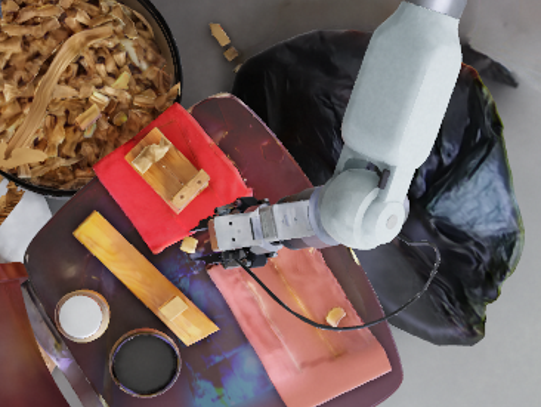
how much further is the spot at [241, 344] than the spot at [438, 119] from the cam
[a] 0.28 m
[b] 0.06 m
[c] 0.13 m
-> [a]
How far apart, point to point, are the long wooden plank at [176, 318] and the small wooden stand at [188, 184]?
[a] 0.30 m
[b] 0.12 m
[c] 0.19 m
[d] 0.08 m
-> [c]
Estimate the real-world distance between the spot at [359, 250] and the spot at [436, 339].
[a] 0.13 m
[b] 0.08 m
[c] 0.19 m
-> [c]
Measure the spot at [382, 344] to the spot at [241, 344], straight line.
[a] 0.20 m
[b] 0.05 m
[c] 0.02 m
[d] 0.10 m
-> [a]
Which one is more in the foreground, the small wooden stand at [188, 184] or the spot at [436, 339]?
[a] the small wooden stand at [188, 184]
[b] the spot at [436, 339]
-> [a]
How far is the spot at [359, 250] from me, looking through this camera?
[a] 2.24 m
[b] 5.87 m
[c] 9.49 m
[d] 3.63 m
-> [a]
